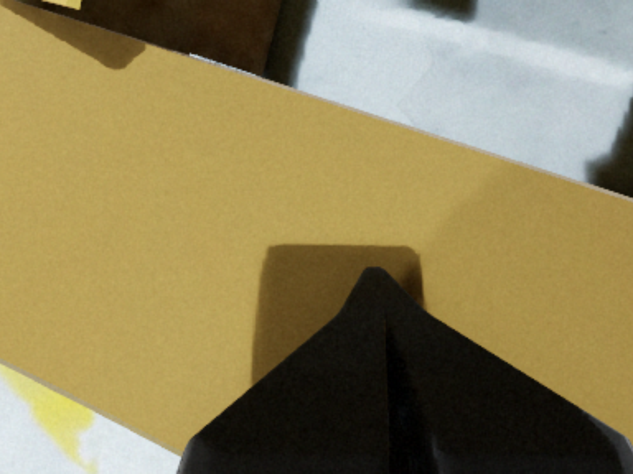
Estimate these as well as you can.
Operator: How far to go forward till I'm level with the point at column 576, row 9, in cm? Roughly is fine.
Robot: 40 cm
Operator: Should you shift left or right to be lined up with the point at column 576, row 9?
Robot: right
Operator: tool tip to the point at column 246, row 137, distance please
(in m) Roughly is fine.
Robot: 0.08 m
